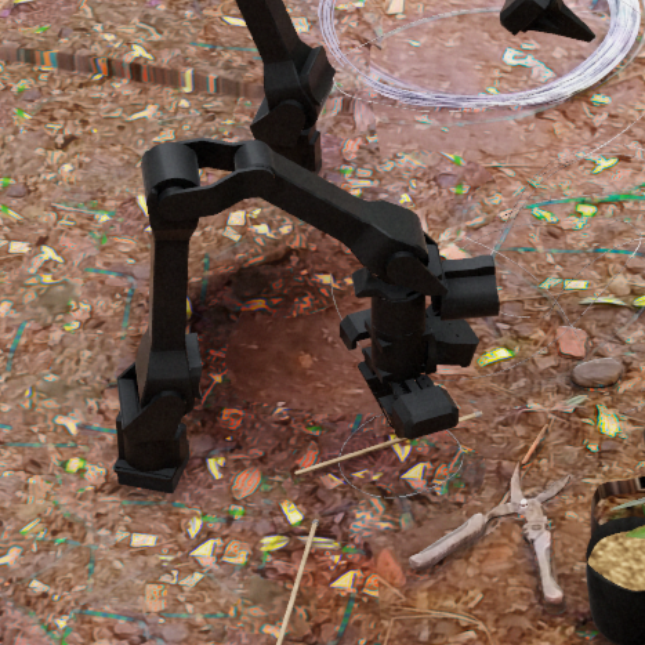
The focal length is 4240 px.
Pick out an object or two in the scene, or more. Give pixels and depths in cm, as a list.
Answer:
- wire coil [590,69]: 492.4 cm

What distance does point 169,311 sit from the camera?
4330mm

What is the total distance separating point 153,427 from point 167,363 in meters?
0.076

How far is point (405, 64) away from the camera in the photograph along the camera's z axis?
499.7cm

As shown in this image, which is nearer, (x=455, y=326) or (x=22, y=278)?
(x=455, y=326)

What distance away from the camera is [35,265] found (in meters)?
4.749

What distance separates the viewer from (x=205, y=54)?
4.995m

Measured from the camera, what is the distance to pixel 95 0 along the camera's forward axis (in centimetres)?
508.1

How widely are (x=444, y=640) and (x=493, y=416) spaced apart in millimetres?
343

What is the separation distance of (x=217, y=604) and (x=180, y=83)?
33.53 inches

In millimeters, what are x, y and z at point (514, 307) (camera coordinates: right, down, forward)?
(212, -17, 4679)

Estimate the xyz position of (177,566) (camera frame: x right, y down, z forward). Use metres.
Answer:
(-0.150, 0.253, 4.390)

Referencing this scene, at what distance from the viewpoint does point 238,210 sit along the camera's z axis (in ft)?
15.785

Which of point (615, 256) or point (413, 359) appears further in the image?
point (615, 256)

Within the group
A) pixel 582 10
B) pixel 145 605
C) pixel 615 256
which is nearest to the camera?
pixel 145 605

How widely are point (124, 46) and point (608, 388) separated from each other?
79.9 cm

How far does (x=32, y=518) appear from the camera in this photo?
4450 mm

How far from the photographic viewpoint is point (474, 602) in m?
4.338
